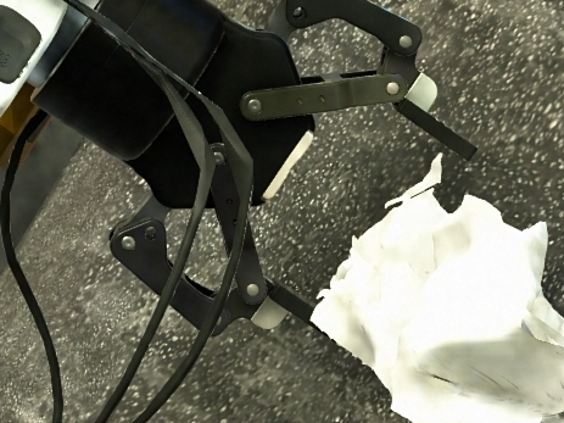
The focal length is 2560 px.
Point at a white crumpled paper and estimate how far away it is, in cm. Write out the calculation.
Pixel: (417, 318)
Edge pixels: (392, 397), (545, 254)
Apparent size = √((545 − 392)² + (397 − 254)²) = 209 px
Physical size ≈ 8.7 cm
Distance = focal length × physical size ÷ apparent size = 2560 × 8.7 ÷ 209 = 106.6 cm
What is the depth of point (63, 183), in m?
1.36
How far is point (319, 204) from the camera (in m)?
1.19
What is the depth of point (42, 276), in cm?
133.2
